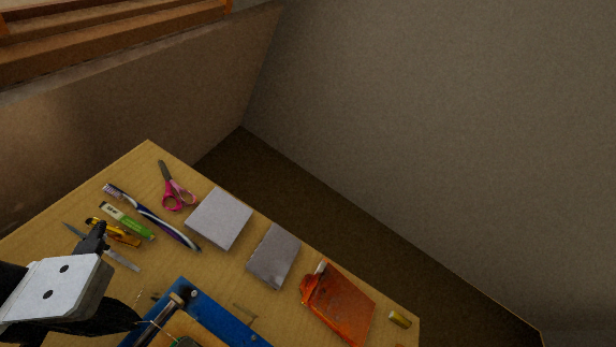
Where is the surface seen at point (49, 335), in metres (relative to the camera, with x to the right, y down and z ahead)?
(-0.326, 0.205, 0.291)

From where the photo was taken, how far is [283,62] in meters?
1.247

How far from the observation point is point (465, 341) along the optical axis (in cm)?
157.8

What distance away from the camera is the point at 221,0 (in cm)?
75.7

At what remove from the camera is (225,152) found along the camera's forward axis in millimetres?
1473

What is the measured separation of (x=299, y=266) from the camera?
19.76 inches

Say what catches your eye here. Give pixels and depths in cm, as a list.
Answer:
- orange flat package [342, 301]: 48.8 cm
- pink scissors [170, 192]: 44.7 cm
- white square box [207, 221]: 44.0 cm

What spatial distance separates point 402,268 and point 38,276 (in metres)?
1.791

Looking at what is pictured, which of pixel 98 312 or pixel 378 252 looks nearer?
pixel 98 312

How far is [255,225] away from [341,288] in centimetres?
22.0

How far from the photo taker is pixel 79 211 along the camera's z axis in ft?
1.222

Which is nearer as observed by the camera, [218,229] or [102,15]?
[218,229]

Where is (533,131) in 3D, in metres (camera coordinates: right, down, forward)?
(0.950, -0.176, 1.069)

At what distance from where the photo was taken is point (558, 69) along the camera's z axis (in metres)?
0.912

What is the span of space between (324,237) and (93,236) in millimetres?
1352

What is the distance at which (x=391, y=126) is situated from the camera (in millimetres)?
1274

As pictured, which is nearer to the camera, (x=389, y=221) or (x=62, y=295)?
(x=62, y=295)

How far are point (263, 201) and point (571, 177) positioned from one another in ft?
4.825
